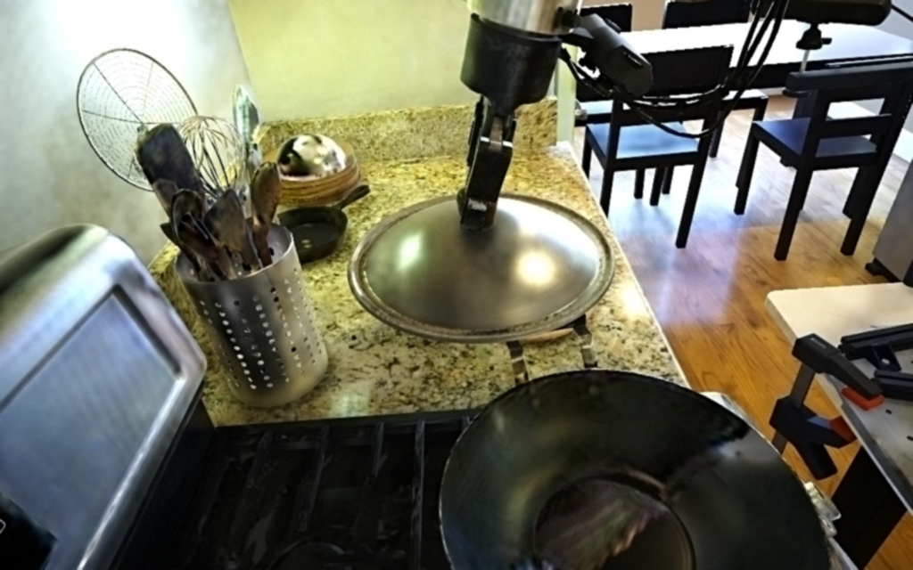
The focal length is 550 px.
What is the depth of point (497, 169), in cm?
43.3
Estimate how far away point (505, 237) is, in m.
0.515
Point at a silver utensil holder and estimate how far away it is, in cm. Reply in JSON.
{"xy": [305, 354], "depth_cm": 62.1}
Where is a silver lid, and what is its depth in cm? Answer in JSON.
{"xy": [416, 281], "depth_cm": 49.6}
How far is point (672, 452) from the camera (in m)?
0.482
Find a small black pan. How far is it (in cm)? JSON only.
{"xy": [311, 232], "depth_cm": 95.7}
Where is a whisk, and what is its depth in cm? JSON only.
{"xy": [199, 123], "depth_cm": 58.9}
